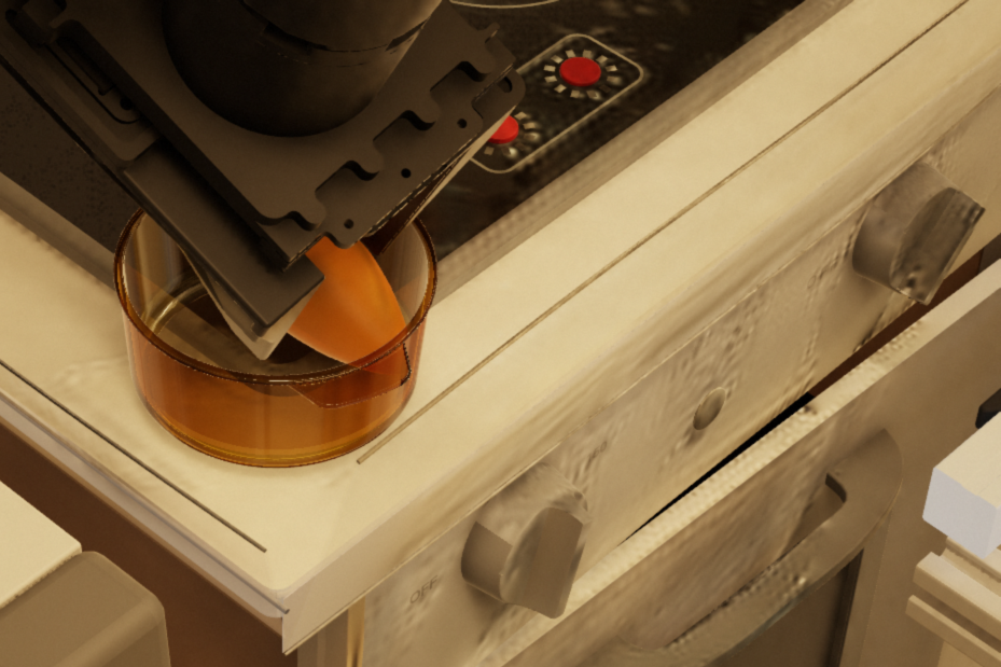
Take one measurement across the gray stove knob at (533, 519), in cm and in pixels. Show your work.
Real span: about 4.1 cm
Endpoints: (506, 603), (551, 464)
Span in pixels = sqrt((551 - 506)^2 + (603 - 464)^2) = 146 px
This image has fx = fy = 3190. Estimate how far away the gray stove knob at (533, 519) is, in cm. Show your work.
Depth = focal length * real span / span in pixels = 3190 * 4.1 / 146 = 89.6 cm
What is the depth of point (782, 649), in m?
1.128
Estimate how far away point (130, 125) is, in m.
0.766
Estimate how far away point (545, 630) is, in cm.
96.7
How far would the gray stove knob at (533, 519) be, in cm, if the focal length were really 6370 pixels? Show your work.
Depth = focal length * real span / span in pixels = 6370 * 4.1 / 146 = 178.9 cm
